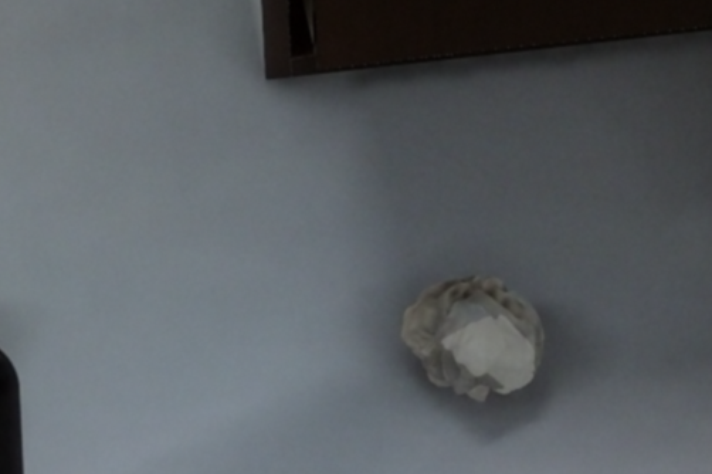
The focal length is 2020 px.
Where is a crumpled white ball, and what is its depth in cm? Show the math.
Location: (468, 348)
Edges: (438, 282), (514, 390)
Size in the image = sqrt((514 - 438)^2 + (390 - 282)^2) = 132 px
True size: about 3.9 cm
Depth = focal length * true size / size in the image = 2020 * 3.9 / 132 = 59.7 cm
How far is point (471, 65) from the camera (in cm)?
69.6
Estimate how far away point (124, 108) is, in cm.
69.0
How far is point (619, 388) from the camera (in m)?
0.581
